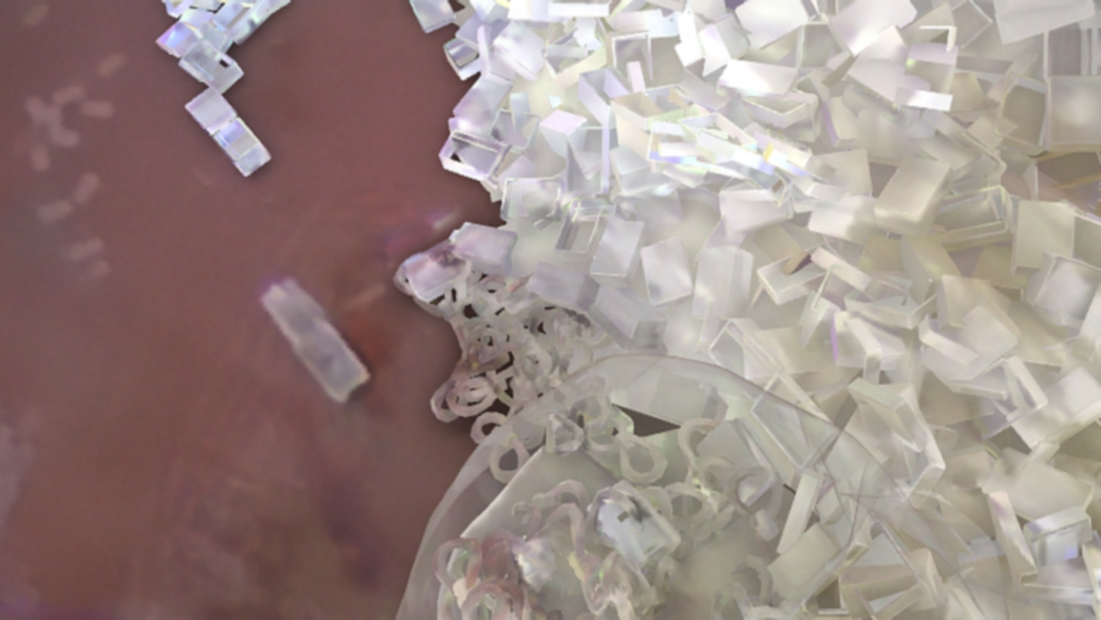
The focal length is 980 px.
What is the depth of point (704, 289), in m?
0.374
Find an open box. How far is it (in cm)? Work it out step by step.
Location: (1040, 534)
Edge pixels: (1028, 548), (1090, 526)
Span in the image = sqrt((1090 - 1028)^2 + (548 - 526)^2) = 66 px
Real span: about 1.9 cm
Distance from the camera = focal length * real span / span in the image = 980 * 1.9 / 66 = 28.2 cm
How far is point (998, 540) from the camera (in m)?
0.315
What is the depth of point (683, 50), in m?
0.411
